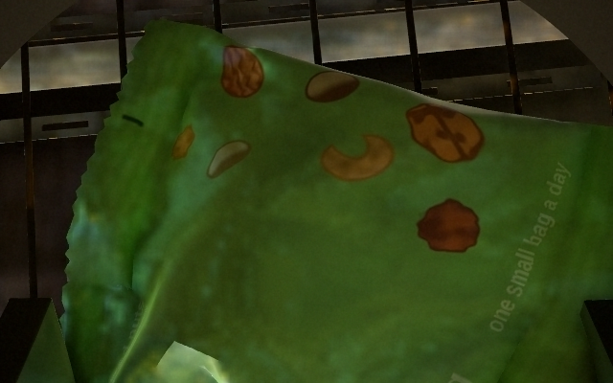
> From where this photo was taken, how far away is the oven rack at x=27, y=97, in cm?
14.5 cm
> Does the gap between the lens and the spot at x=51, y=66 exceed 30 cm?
No
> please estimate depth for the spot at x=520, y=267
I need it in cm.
12.2 cm
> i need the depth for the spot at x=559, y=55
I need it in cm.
19.1 cm
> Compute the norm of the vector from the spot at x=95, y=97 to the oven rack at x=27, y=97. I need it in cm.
4.3 cm
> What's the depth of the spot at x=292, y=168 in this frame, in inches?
4.8 in
